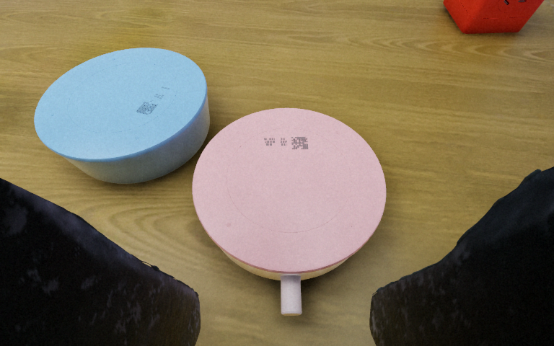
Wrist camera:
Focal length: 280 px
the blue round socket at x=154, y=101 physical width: 0.100 meters
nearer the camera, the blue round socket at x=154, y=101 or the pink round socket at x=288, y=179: the pink round socket
